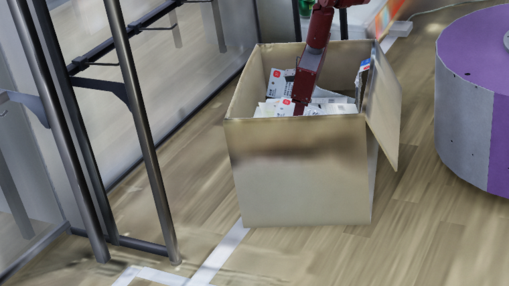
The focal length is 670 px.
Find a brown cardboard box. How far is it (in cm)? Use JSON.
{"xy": [288, 152], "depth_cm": 143.0}
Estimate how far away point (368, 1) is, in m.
1.398
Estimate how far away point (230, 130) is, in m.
1.406
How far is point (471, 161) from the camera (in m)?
1.508
